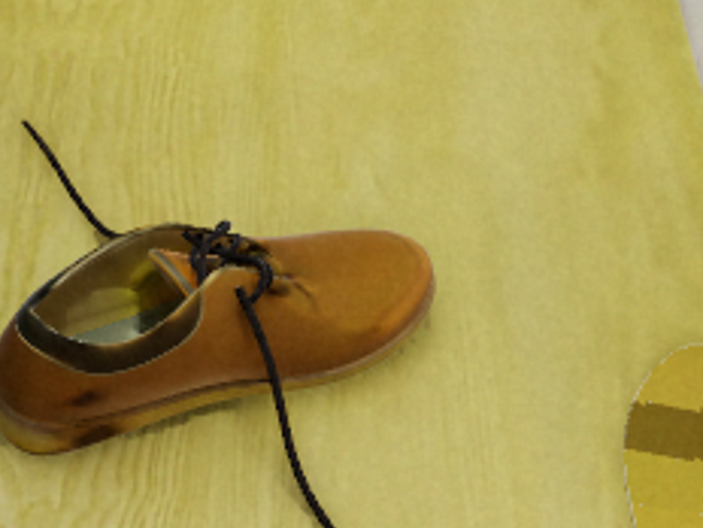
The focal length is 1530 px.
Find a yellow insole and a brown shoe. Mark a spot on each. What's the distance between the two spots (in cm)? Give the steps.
Yellow insole: pixel (701, 432), depth ≈ 84.5 cm
Brown shoe: pixel (346, 308), depth ≈ 83.9 cm
Gap in the image plane ≈ 20.7 cm
Depth gap = 84.5 − 83.9 = 0.6 cm
Distance = √(gap in the image plane² + depth gap²) = √(20.7² + 0.6²) = 20.7 cm
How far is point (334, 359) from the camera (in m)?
0.849
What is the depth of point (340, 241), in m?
0.872
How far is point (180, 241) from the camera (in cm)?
84.5
